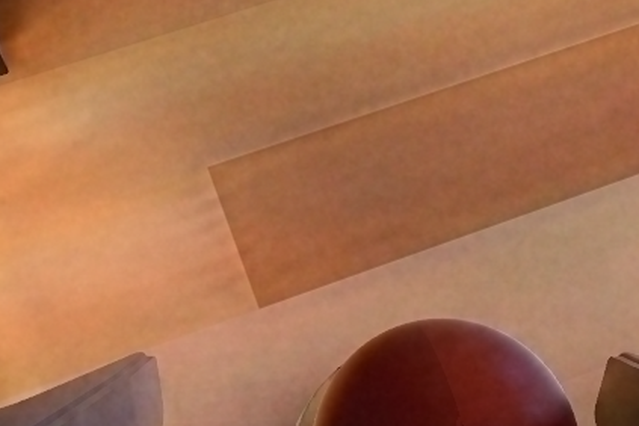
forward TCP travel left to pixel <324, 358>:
3.7 cm
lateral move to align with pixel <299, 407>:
left 1.1 cm
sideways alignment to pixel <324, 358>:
left 0.6 cm
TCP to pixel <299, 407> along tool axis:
2.9 cm
